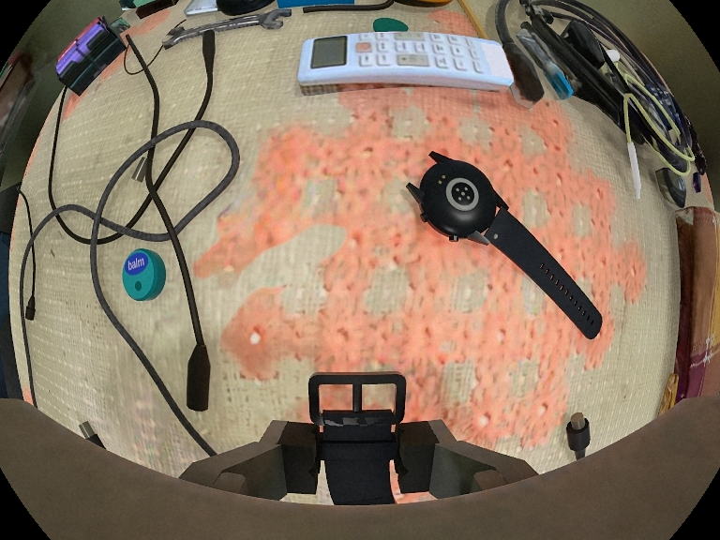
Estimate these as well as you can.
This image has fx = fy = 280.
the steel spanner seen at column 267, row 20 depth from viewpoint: 15.4 cm
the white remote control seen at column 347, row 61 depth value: 13.9 cm
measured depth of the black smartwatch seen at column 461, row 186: 14.0 cm
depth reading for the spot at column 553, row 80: 15.3 cm
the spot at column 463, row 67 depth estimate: 14.0 cm
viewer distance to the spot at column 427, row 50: 14.1 cm
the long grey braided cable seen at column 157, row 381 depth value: 13.5 cm
